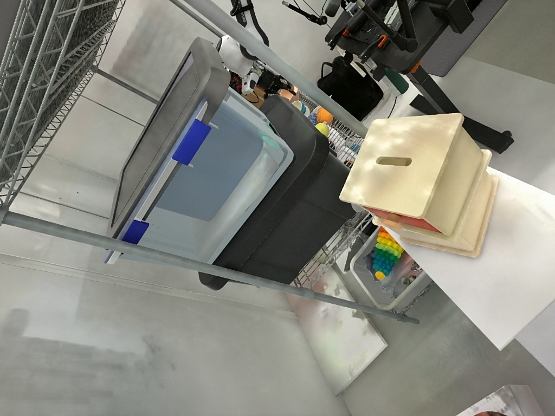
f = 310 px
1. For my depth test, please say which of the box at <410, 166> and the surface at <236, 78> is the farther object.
It's the surface at <236, 78>.
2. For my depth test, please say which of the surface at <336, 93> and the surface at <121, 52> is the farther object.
It's the surface at <336, 93>.
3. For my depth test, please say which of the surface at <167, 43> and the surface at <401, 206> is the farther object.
It's the surface at <167, 43>.
